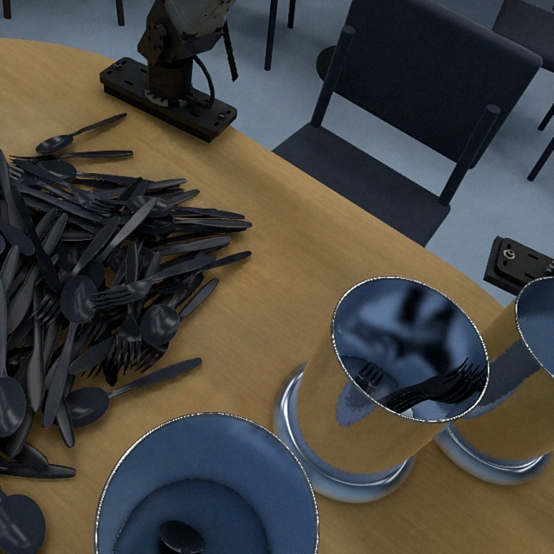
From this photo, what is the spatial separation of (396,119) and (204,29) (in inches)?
26.00

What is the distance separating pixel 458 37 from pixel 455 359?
31.26 inches

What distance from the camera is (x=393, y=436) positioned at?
1.293 feet

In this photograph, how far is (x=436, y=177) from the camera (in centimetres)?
204.2

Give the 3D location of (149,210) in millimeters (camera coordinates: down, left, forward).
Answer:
(-74, 142, 580)

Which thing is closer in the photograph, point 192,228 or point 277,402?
point 277,402

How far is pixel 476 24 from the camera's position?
0.997 metres

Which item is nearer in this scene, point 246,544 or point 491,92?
point 246,544

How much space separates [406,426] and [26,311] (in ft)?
1.189

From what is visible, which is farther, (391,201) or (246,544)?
(391,201)

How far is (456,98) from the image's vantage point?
3.544 ft

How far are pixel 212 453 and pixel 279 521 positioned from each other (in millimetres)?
71

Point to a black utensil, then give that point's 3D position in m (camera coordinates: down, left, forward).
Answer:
(56, 297), at (0.020, 0.218, 0.517)

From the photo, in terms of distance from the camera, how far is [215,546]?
417 millimetres

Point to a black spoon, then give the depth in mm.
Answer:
(170, 531), 407 mm

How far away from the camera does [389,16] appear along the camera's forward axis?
1.059m

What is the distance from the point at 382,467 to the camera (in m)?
0.451

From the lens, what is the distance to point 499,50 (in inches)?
38.62

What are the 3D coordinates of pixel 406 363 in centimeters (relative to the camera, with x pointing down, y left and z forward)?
(8.6, -12.9, 51.9)
